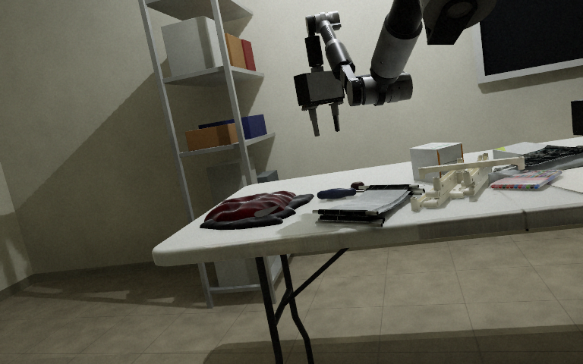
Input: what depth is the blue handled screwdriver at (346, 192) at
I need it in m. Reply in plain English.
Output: I'd say 1.25 metres.
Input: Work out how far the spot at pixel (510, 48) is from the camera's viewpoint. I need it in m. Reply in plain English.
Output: Looks like 2.56 metres.
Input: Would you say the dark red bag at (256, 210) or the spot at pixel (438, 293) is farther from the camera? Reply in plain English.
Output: The spot at pixel (438, 293) is further away.
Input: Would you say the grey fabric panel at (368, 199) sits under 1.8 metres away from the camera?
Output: Yes.
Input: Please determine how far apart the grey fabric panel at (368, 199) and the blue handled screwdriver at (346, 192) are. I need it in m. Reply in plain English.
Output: Roughly 0.16 metres in a straight line.
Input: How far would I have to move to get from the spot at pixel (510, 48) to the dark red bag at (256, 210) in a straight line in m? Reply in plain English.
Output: Looks like 2.21 metres.
